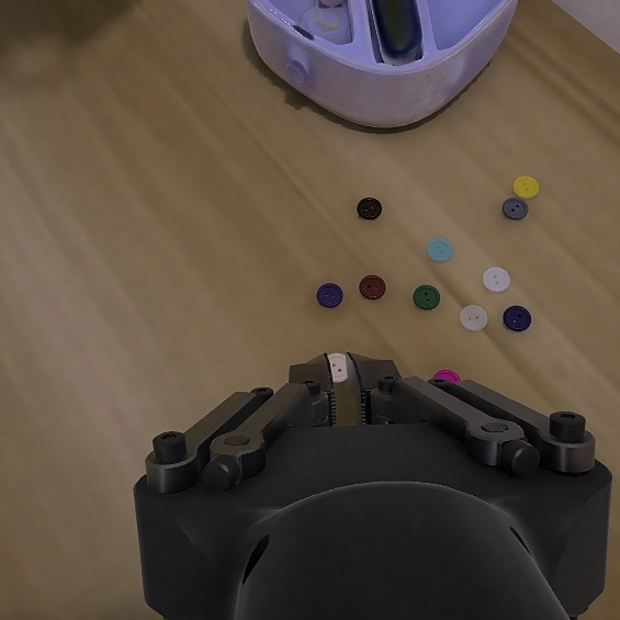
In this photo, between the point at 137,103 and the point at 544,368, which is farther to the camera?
the point at 137,103

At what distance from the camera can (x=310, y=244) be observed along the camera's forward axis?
27.4 centimetres

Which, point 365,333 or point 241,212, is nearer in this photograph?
point 365,333

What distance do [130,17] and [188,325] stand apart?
0.188 m

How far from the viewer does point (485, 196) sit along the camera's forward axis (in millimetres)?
281

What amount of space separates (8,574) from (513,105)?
29.9 centimetres

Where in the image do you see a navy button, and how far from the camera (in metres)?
(521, 320), 0.255 metres

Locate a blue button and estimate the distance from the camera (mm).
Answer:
[446,245], 269 mm

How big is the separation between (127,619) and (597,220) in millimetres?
251

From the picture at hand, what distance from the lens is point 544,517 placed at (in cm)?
10.7

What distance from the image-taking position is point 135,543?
228 mm

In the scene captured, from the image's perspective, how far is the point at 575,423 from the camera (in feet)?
0.381

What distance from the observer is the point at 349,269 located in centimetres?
26.9

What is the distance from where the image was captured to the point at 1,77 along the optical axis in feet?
1.041

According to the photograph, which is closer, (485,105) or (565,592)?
(565,592)

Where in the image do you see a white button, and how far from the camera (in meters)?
(503, 278), 0.262 meters

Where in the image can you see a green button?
[418,297]

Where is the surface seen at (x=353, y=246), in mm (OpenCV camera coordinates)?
(20, -29, 273)

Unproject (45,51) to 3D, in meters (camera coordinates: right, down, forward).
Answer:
(-0.143, -0.140, 0.323)

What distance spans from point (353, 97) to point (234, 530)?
219 mm

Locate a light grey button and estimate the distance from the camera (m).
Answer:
(464, 313), 0.256 m

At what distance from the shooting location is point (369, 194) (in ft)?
0.928
